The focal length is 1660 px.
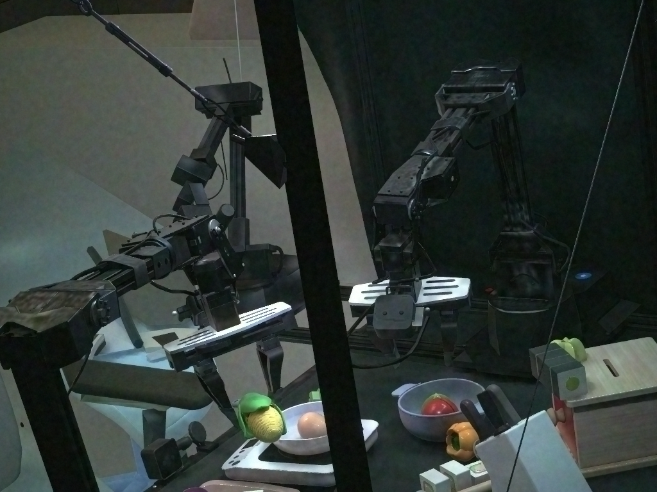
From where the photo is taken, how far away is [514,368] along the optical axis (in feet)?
7.763

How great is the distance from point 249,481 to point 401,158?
2.166 ft

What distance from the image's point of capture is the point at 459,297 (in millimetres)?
2030

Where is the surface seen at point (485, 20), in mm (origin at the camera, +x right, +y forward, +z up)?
(234, 2484, 338)

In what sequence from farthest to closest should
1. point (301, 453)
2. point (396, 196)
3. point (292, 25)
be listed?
point (301, 453) → point (396, 196) → point (292, 25)

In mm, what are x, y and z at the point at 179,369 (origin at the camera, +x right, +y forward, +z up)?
(-167, 1869, -139)

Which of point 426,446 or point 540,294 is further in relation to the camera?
point 540,294

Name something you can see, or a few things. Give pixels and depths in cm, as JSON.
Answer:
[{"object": "toy utensil", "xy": [486, 407], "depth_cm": 194.0}]

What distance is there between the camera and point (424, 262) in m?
2.689

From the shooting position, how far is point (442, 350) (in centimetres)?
249.0

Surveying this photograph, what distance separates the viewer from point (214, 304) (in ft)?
6.166

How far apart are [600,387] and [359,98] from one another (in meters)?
0.747

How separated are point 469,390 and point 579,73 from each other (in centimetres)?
55.8

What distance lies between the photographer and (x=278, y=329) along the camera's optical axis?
6.231 ft

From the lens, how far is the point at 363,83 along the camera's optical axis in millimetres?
2611

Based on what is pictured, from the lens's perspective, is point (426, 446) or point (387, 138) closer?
point (426, 446)

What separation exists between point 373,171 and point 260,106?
0.685 feet

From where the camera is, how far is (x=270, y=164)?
118.3 centimetres
